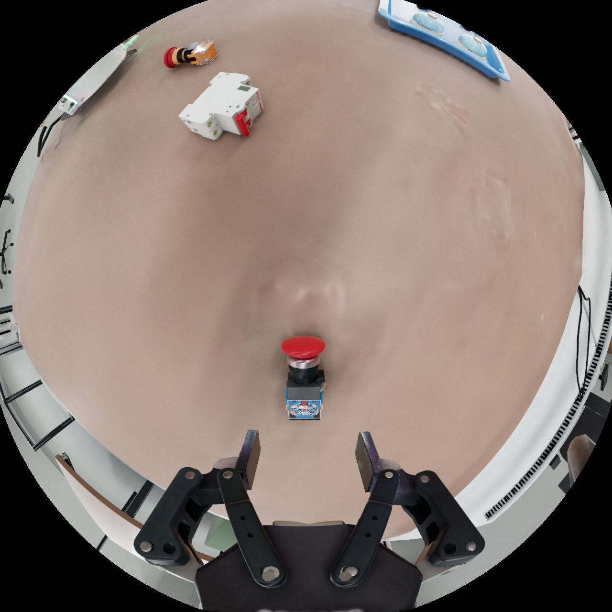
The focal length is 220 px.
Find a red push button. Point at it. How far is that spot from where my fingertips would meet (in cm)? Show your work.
Where the fingertips would meet: at (306, 435), depth: about 13.5 cm
Red push button: at (297, 349), depth: about 17.7 cm
Ahead = object depth - fingertip depth = 17.7 - 13.5 = 4.2 cm
Right of the fingertips: about -0.7 cm
Down from the fingertips: about -5.4 cm
Distance = sqrt(ahead^2 + right^2 + down^2) = sqrt(4.2^2 + (-0.7)^2 + (-5.4)^2) = 6.9 cm
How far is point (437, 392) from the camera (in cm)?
22.5
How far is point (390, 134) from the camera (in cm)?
17.7
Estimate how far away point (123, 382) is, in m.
0.226
